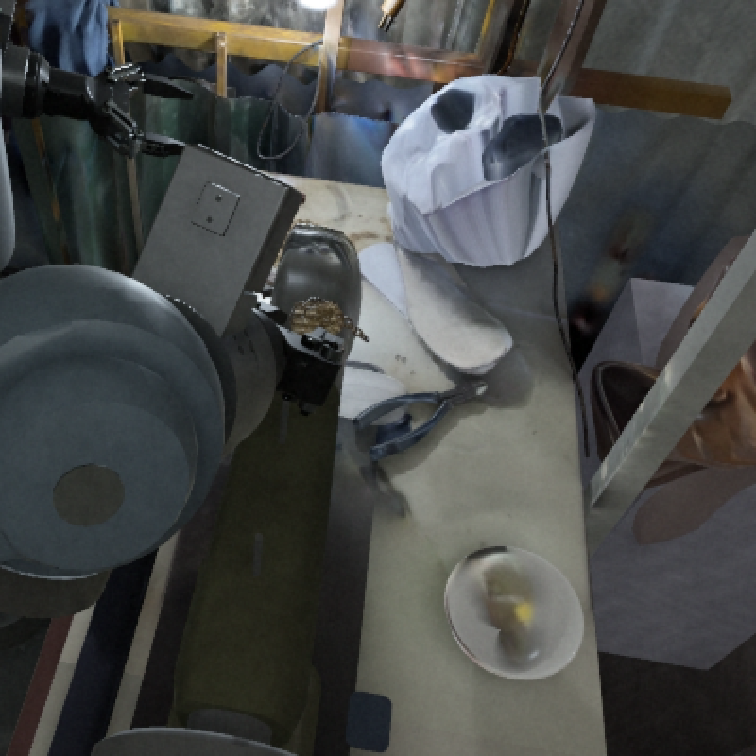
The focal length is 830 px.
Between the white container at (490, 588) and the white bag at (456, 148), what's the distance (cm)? roughly 46.5 cm
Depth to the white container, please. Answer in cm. It's roughly 74.6 cm from the lens.
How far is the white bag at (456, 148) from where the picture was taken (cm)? Around 90.2 cm.
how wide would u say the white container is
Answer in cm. It's about 11.2 cm across.
